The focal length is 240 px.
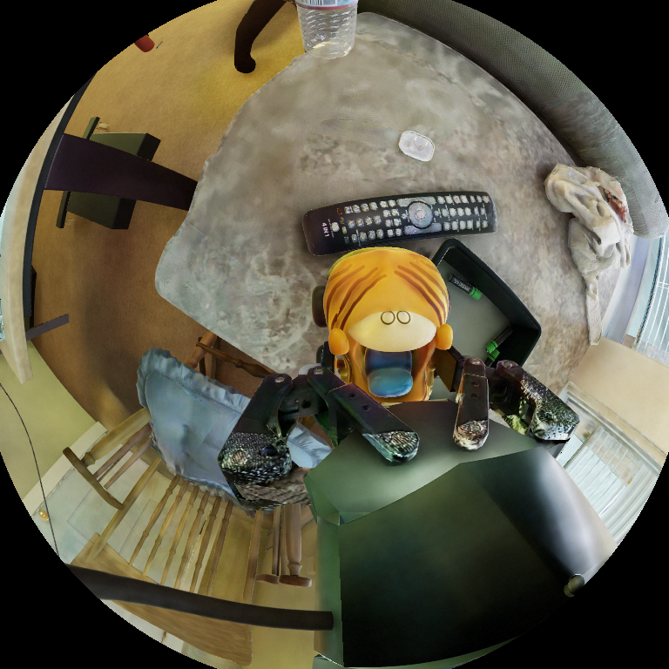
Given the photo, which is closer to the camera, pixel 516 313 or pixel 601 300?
pixel 516 313

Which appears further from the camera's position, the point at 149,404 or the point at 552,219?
the point at 149,404

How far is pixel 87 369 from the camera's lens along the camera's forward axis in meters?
0.948

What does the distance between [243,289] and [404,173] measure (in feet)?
0.715

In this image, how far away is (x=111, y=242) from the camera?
74.1 centimetres

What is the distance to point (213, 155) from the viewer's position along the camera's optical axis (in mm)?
205

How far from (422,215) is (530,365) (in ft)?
0.911

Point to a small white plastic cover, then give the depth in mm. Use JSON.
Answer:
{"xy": [408, 146], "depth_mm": 203}

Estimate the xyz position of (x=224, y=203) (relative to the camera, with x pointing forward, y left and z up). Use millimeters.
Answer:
(224, 122, 145)

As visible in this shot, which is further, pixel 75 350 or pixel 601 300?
pixel 75 350

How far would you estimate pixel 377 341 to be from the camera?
122 millimetres

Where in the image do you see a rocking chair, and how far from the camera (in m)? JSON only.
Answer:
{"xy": [106, 447], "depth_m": 0.314}

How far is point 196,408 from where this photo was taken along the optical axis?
1.404 ft

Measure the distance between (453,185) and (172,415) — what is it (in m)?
0.643

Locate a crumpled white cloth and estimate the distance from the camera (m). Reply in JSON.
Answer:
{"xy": [590, 256], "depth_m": 0.187}

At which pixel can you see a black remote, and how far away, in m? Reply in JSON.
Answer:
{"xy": [439, 212], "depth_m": 0.206}

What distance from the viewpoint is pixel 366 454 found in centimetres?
6.9

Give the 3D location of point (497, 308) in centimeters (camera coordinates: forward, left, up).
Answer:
(25.1, -20.0, 3.1)

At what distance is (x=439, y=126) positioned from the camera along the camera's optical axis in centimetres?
19.3

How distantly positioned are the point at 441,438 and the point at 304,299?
0.211m

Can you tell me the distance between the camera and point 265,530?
4.273 feet
